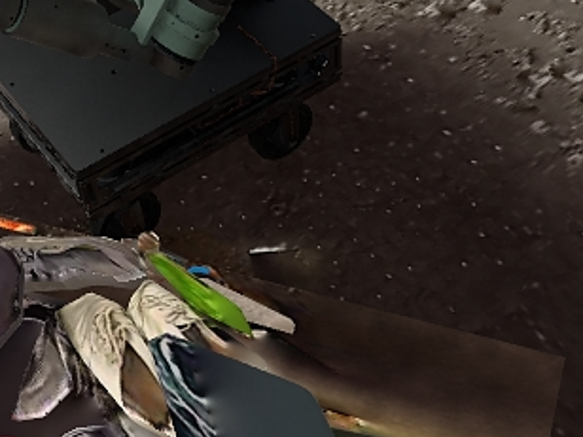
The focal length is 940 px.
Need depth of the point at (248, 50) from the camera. 5.7 feet
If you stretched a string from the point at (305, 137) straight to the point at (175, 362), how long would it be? 3.4 feet
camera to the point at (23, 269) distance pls 4.1 feet
